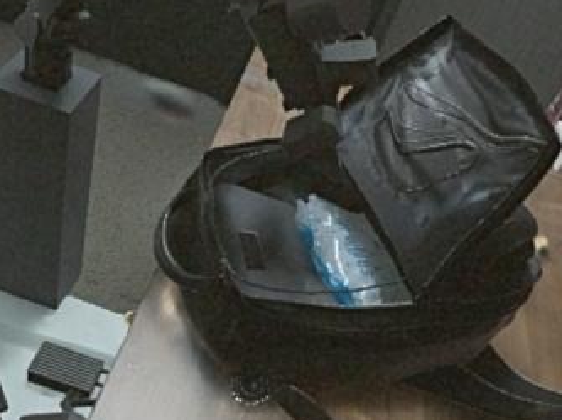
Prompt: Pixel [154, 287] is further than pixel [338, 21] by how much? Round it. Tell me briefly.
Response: Roughly 16 cm.

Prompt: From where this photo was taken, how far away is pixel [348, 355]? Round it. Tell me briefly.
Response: I'd say 69 cm.

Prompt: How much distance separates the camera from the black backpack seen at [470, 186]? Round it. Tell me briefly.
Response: Roughly 71 cm from the viewpoint.

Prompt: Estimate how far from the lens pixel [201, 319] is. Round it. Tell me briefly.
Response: The depth is 70 cm.

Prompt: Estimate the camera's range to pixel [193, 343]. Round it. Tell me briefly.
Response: Looks like 74 cm.

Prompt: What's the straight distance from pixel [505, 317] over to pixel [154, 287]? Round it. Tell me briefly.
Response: They're about 43 cm apart.

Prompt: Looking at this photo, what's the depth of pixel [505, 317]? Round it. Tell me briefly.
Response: Close to 76 cm.

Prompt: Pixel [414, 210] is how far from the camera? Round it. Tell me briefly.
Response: Approximately 76 cm.

